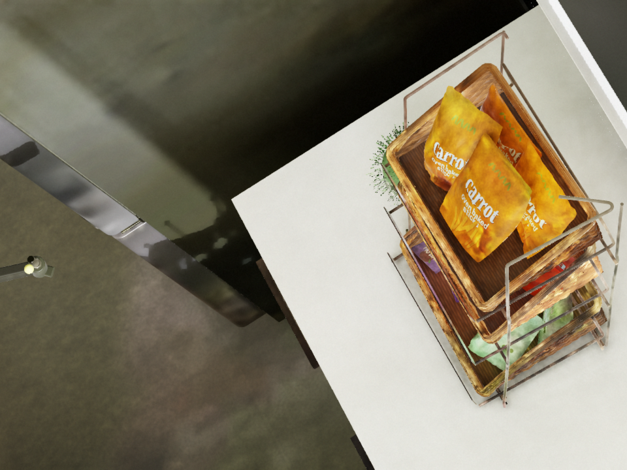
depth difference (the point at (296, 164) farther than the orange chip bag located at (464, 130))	56 centimeters
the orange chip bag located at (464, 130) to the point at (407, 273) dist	49 centimeters
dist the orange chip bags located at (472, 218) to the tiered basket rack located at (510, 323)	16 centimeters
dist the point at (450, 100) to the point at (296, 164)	61 centimeters
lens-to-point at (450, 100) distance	356 centimeters
